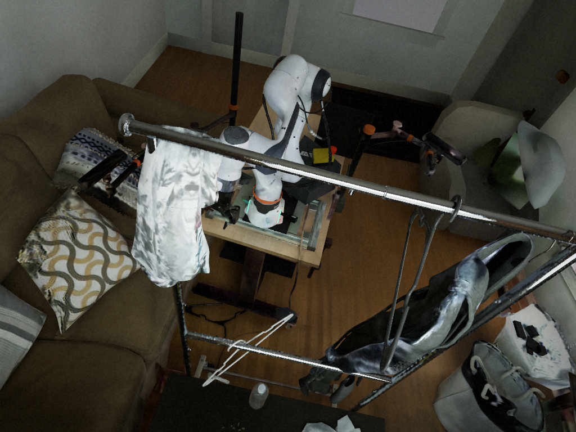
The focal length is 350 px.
distance camera the spot at 328,305
=> about 7.3 ft
What's the range from the camera to the clothes rack near 570,257?
=> about 1.9 ft
What's the range from the camera to the spot at 60,257?
=> about 4.6 ft
How far back from the lens is the basket near 480,403?
=> about 5.5 ft
How far is the clothes hanger near 386,363 from where the picture was taken?
=> about 1.8 ft
Say the depth of the clear plastic bottle near 256,402.
=> about 4.2 ft
Determine the distance from the clothes hanger near 386,363 to the clear plastic bottle near 256,402.
=> about 3.0 ft
camera to the spot at 53,214 distance pls
=> about 4.9 ft
